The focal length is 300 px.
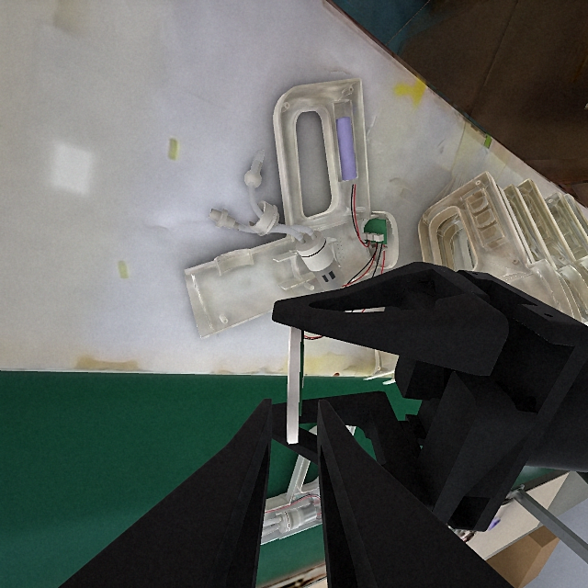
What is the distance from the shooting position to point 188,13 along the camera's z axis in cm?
20.6

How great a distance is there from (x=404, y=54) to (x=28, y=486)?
1.44 m

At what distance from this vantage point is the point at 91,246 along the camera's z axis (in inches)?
8.80

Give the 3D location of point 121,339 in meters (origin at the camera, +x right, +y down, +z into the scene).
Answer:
(-0.147, 0.039, 0.255)

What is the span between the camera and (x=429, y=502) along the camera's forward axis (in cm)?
12.1

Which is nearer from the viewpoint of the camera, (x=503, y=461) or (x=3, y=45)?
(x=503, y=461)

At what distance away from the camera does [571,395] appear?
11.5 centimetres

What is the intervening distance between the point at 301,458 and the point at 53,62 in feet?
1.58

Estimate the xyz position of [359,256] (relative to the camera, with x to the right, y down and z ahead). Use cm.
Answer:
(7.3, -4.2, 33.4)

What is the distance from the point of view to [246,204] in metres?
0.27

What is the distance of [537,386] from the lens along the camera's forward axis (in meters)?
0.10

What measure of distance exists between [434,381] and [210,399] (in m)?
0.27

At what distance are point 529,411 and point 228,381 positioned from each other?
300 mm

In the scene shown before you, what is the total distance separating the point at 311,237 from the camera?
10.25 inches

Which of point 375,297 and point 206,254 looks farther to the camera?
point 206,254

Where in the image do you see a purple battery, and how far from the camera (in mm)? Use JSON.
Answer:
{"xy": [345, 130], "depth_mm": 264}

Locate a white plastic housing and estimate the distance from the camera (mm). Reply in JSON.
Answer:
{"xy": [343, 208], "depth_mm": 302}

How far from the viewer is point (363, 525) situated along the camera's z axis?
49 millimetres

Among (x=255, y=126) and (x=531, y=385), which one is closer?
(x=531, y=385)
